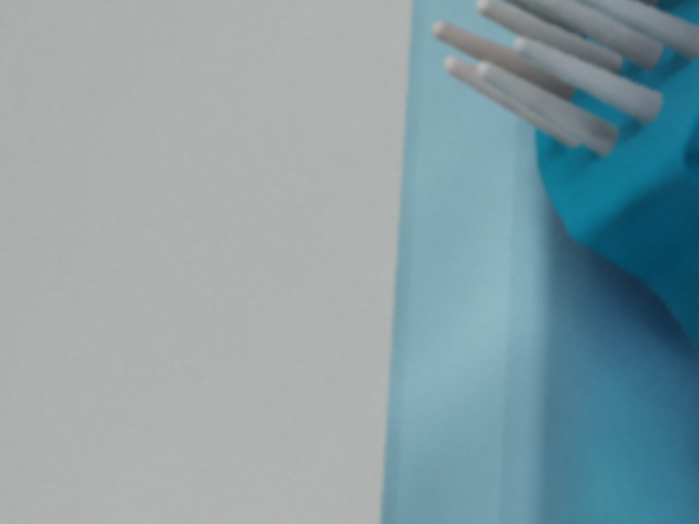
From this vantage point, how far off is pixel <557, 116>?
approx. 0.417 m
I'd like the distance from the camera to pixel <494, 179>.
approx. 0.440 m
Checking: how far is pixel <552, 366> from my camera right now?
approx. 0.422 m
Find the depth of pixel <426, 204>.
approx. 0.449 m
distance from camera to pixel <596, 393>?
approx. 0.423 m
